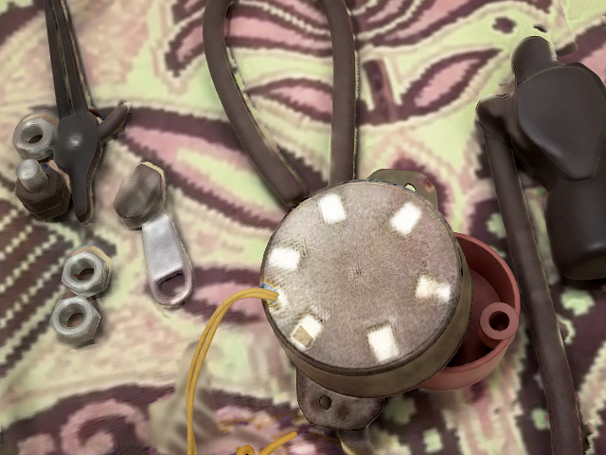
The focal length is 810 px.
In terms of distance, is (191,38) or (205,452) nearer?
(205,452)

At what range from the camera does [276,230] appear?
0.650 feet

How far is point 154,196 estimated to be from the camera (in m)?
0.24

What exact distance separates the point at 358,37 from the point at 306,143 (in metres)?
0.05

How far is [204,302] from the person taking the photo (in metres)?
0.23

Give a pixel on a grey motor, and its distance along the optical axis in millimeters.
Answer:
(369, 243), 192 millimeters

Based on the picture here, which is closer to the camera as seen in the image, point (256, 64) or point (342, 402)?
point (342, 402)

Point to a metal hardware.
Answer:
[144,205]

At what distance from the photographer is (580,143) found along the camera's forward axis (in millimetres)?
228

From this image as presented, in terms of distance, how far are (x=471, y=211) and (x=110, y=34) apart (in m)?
0.14

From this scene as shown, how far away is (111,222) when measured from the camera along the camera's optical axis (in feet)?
0.82

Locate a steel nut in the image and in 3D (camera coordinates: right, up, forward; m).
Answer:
(69, 333), at (-0.065, -0.030, 0.225)

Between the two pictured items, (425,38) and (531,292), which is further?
(425,38)

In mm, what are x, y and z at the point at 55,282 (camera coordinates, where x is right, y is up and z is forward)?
(-74, -16, 240)

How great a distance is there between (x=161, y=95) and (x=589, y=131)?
137 millimetres

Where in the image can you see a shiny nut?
[27,131]

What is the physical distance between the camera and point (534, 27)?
27.6cm

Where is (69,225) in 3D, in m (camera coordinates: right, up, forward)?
(-0.072, 0.001, 0.249)

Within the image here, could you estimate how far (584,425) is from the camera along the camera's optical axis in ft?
0.70

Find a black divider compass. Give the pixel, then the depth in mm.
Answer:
(84, 137), 258 mm

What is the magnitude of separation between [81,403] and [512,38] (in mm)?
181

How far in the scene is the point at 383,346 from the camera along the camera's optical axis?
0.599 feet
